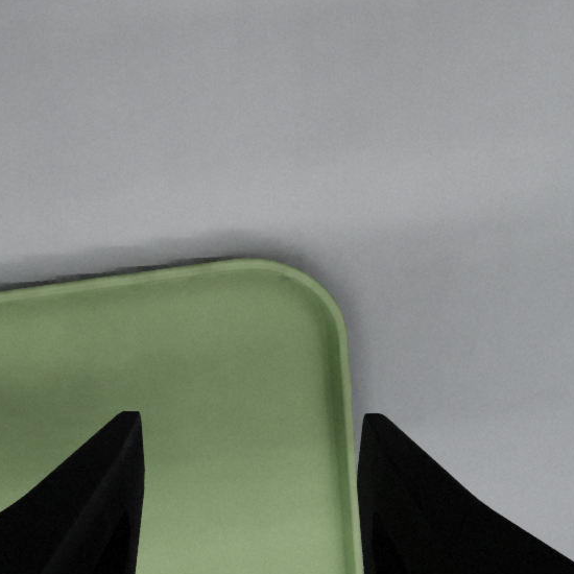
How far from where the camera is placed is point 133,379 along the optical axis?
0.891 ft

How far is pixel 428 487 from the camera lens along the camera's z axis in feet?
0.281

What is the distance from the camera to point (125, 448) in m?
0.100

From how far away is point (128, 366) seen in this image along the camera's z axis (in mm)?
269

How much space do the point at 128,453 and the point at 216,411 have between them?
182 millimetres

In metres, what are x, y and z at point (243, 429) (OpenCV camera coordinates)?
(-0.016, 0.054, 0.289)

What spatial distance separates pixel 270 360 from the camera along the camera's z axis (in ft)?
0.902

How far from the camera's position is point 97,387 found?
0.891ft

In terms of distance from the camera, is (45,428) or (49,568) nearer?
(49,568)

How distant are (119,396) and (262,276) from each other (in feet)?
0.228

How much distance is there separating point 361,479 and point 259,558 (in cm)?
22.6

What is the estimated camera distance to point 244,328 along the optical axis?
26.7 cm

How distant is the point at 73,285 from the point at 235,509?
0.403 feet

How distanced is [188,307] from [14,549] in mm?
192

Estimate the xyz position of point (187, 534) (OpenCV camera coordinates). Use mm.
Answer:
(-41, 102, 311)

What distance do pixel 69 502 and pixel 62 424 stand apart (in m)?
0.208

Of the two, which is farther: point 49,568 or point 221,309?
point 221,309

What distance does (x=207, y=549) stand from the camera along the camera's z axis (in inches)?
12.47

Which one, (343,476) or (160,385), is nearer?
(160,385)

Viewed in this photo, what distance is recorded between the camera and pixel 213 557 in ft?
1.048

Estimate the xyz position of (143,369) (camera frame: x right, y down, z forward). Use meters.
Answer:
(-0.051, 0.030, 0.270)

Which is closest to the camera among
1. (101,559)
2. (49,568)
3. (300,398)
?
(49,568)

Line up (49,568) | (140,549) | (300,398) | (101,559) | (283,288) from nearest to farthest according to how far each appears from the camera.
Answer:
(49,568), (101,559), (283,288), (300,398), (140,549)
